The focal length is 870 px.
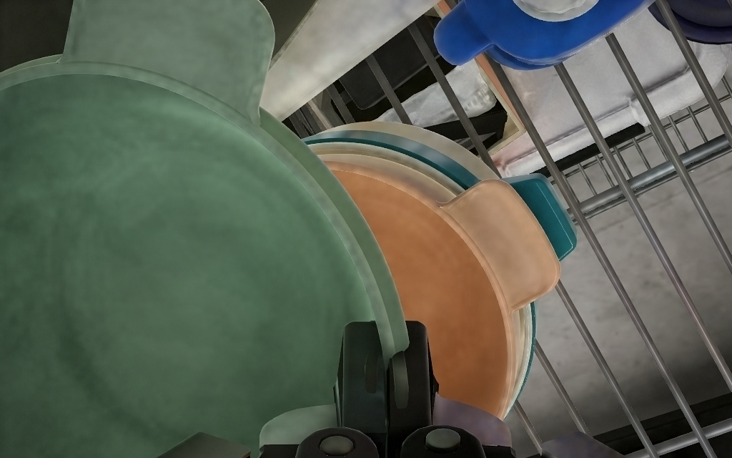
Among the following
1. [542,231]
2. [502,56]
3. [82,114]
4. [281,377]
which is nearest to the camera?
[82,114]

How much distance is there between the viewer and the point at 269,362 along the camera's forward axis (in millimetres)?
205

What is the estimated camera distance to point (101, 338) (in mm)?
218

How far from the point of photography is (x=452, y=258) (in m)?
0.316

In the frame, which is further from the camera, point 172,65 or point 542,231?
point 542,231

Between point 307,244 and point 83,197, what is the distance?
0.187 ft

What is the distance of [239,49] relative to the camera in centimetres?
15.1

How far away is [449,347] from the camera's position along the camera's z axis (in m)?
0.325

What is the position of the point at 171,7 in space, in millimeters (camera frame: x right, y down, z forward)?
(-34, -39, 153)

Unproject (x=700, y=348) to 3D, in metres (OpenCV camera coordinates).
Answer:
(0.416, 0.148, 1.082)

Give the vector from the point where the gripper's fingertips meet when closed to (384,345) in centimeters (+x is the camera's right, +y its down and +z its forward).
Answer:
(-0.1, -0.6, -1.9)

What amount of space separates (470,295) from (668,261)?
0.249 ft

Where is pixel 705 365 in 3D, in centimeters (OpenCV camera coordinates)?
(42.5, 17.0, 108.7)

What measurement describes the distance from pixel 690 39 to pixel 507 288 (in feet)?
1.475

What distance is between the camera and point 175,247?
0.205 m

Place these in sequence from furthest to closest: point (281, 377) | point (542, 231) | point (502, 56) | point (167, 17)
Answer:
point (502, 56), point (542, 231), point (281, 377), point (167, 17)

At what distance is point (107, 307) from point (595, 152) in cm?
58.3

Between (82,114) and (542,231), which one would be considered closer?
(82,114)

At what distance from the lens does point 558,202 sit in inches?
10.85

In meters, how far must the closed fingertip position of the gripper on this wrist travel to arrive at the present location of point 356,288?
0.022

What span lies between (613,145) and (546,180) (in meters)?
0.478

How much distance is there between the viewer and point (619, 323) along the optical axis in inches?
43.33

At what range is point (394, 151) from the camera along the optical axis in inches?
10.92

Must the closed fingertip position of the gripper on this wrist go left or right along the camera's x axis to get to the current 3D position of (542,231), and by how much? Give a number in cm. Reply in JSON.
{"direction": "right", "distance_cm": 4.8}

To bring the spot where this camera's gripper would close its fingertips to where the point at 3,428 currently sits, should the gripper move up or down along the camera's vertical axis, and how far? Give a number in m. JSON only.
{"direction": "down", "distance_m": 0.021}

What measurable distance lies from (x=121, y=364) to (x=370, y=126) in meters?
0.135
